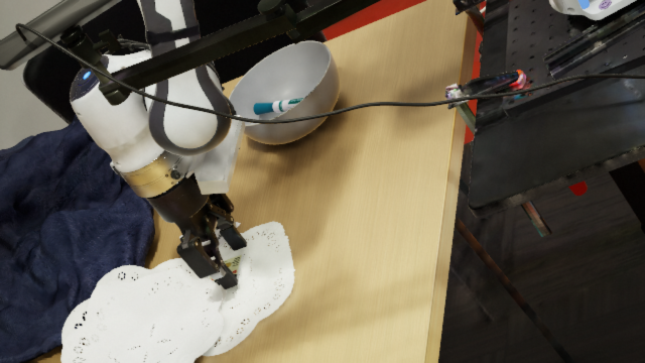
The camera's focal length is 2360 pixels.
How far is the doily located at [124, 316] from where the picture was taken, in metres? Digits only. Answer: 3.16
How big is the depth gap between the spot at pixel [73, 166] and the spot at pixel [403, 292], in metres? Digits only. Answer: 0.57
What's farther from the viewpoint: the white paper doilies located at [264, 293] or the spot at pixel [564, 294]? Answer: spot at pixel [564, 294]
Say the depth of the spot at pixel [155, 213]. Report lengths in metres. Digits only. Answer: 3.36
How far away from the viewer does the spot at pixel [591, 200] sit, in metres? Digits only. Answer: 4.12
What is the depth value of the spot at pixel [412, 303], in metres? Digits only. Answer: 2.87
